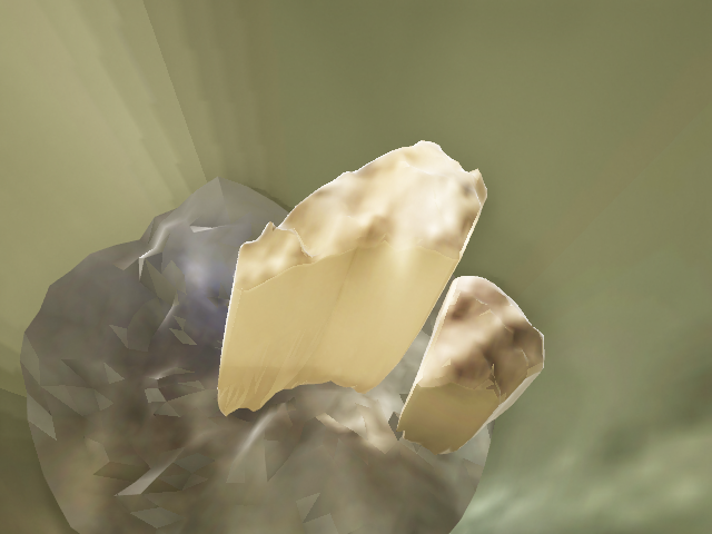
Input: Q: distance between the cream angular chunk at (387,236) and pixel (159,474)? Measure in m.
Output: 0.130 m.
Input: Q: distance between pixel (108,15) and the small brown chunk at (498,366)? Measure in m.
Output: 0.202 m.
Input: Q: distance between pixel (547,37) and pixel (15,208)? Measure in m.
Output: 0.229 m.
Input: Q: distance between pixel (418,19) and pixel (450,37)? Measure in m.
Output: 0.014 m.
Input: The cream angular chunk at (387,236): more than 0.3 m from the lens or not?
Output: No.
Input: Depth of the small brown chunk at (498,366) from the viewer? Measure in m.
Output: 0.129 m.
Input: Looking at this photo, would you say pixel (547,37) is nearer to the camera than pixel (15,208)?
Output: Yes.
